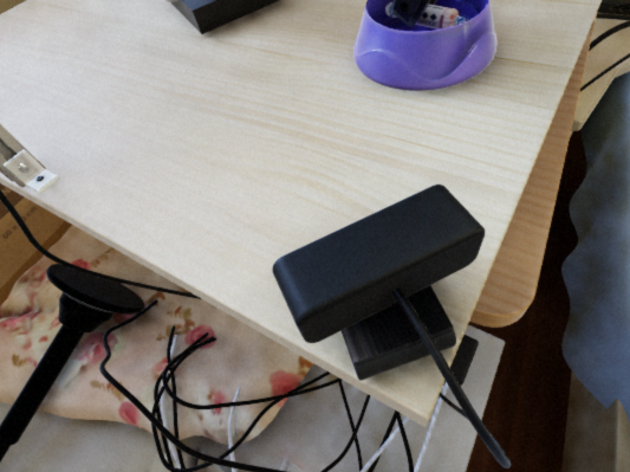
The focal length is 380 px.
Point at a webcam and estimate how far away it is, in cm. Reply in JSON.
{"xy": [355, 280], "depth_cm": 13.4}
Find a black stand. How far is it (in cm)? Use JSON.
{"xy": [79, 290], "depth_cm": 39.8}
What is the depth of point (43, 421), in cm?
47.5
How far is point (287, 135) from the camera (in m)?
0.257
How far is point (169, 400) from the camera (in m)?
0.404
